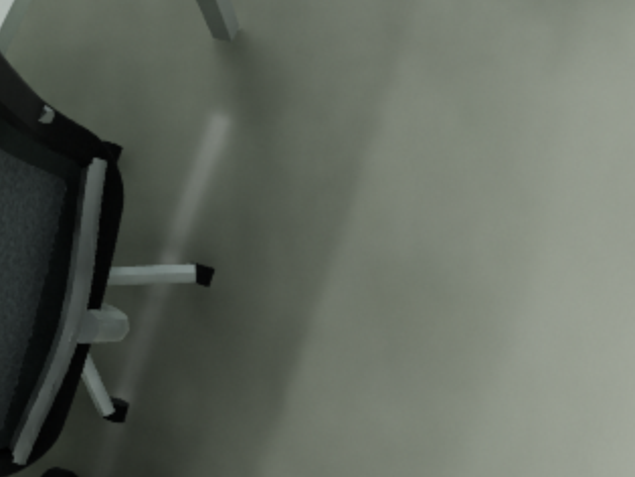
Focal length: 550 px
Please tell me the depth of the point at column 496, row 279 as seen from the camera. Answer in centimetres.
It's about 111.7 cm away.
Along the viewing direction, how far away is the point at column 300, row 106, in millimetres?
Its depth is about 1175 mm.
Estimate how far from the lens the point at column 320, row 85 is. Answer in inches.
Depth: 46.5 in.
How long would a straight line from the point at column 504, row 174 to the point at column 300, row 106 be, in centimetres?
They're about 46.8 cm apart.
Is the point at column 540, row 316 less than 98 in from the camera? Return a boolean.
True
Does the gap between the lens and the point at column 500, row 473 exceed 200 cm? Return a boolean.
False
